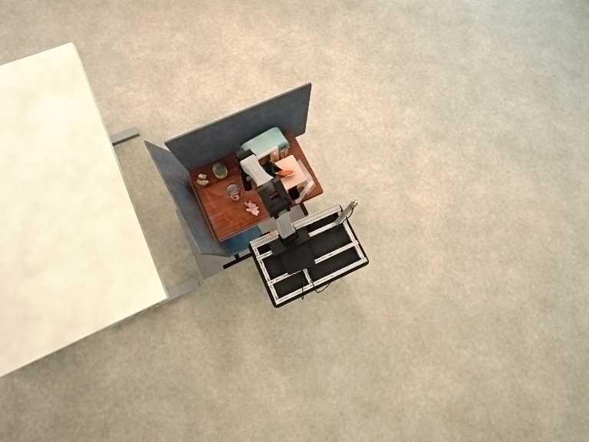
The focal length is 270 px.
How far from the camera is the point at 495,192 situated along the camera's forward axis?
2.13 meters

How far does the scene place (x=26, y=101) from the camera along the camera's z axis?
4.473ft

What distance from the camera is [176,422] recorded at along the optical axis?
169.7 centimetres

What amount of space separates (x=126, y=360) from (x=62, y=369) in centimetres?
40.5

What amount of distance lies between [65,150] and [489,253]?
9.103 feet

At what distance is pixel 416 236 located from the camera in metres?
2.02

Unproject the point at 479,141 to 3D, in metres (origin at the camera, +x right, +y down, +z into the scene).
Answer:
(1.554, -0.666, 2.225)

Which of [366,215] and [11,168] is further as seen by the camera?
[366,215]

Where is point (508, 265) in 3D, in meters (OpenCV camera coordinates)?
(1.618, 0.333, 2.002)

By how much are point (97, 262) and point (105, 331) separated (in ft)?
2.98

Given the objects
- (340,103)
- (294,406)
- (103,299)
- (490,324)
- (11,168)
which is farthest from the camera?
(340,103)

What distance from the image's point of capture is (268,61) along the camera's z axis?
2.32 m

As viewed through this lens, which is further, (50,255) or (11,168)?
(11,168)

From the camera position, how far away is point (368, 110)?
2252 millimetres

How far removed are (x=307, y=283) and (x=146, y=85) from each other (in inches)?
84.89

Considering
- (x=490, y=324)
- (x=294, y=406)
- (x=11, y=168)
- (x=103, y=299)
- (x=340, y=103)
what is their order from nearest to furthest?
(x=103, y=299), (x=11, y=168), (x=294, y=406), (x=490, y=324), (x=340, y=103)

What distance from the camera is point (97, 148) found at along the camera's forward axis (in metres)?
1.32

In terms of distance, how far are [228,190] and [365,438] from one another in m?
1.79

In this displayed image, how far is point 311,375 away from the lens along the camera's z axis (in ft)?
5.86

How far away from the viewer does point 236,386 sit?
5.757 feet

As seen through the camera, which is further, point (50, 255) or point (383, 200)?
point (383, 200)

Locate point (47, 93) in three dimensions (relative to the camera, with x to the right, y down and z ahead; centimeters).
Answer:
(-128.1, -66.4, 137.8)

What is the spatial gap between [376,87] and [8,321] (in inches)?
108.92
